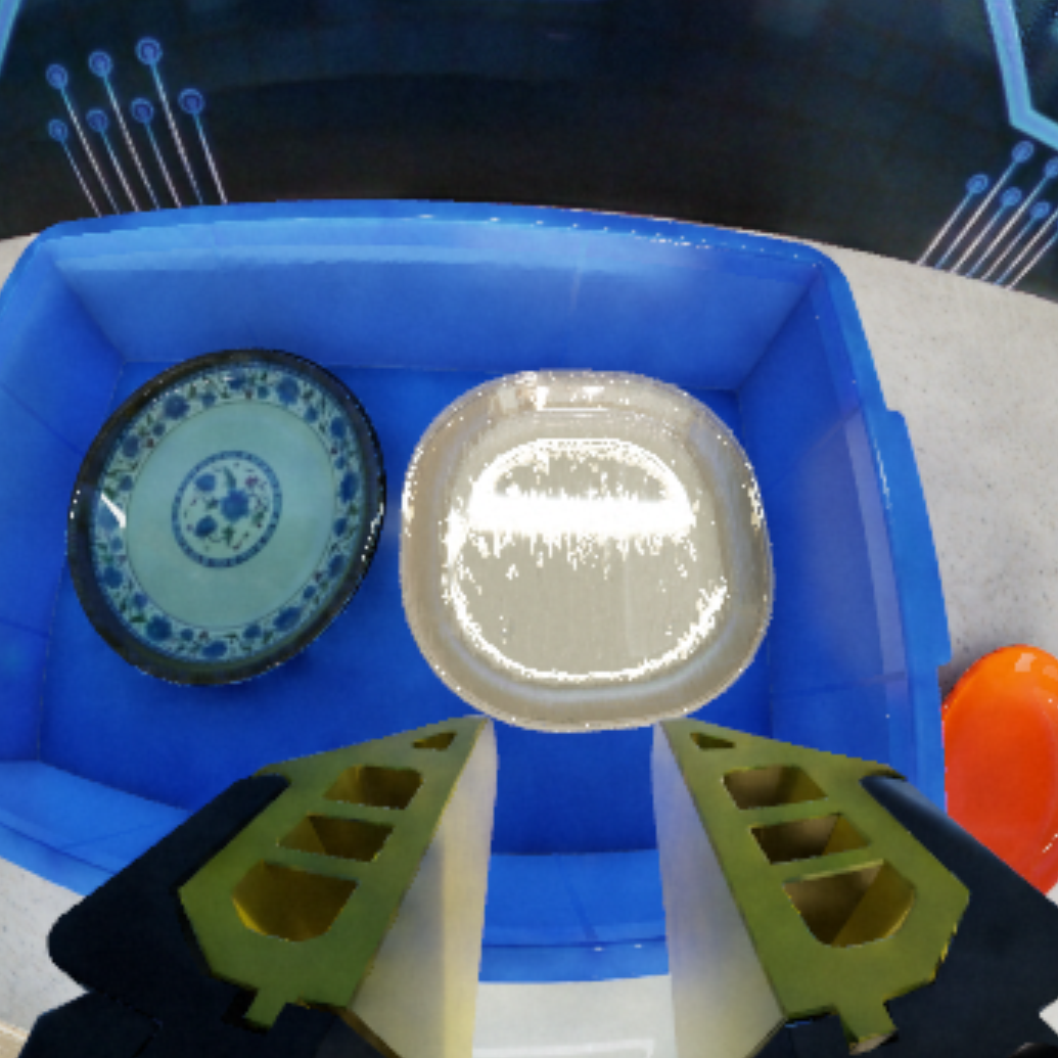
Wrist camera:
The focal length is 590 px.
Q: Distance of the clear plate located at <562, 550> from the lens?
A: 229 mm.
Q: For my lab report, what is the width of the clear plate located at <562, 550>?
A: 143 mm.
Q: In three-dimensional space, how far apart are the teal patterned plate located at <228, 575> and the clear plate located at <562, 550>?
A: 139 mm.
